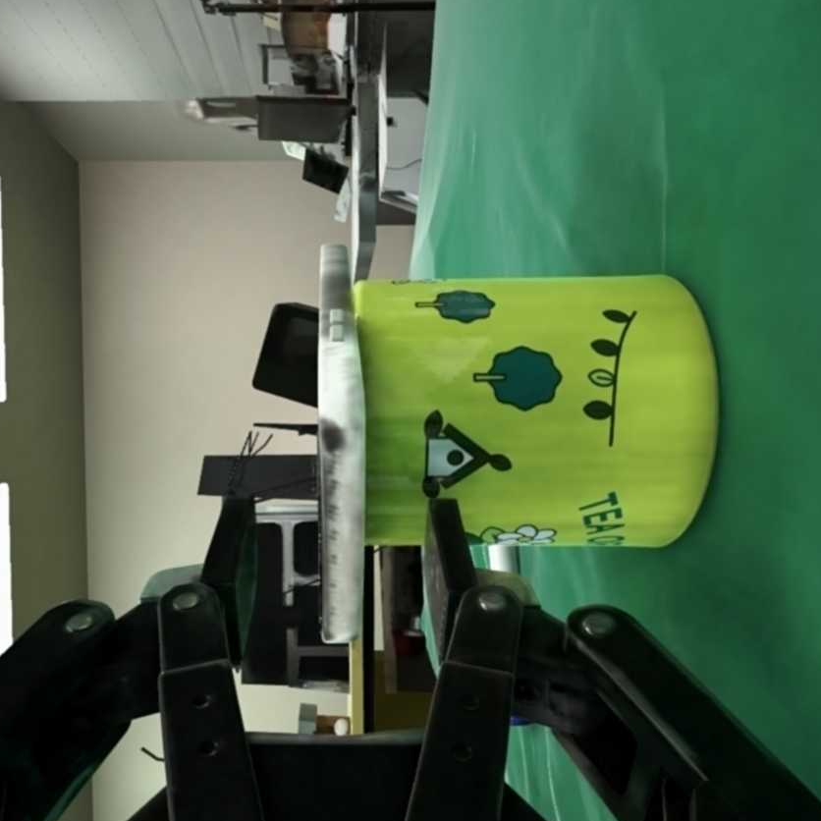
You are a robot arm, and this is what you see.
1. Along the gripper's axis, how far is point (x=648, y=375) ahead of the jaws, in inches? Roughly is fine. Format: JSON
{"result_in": 1}
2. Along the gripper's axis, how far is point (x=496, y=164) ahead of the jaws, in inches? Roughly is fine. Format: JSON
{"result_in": 13}
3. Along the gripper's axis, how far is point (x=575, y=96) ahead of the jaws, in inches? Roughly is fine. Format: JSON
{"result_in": 7}
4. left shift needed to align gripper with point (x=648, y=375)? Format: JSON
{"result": false}
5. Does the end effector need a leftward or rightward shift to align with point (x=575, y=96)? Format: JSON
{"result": "right"}
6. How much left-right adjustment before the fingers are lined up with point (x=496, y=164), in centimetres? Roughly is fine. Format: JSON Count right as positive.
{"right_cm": 10}
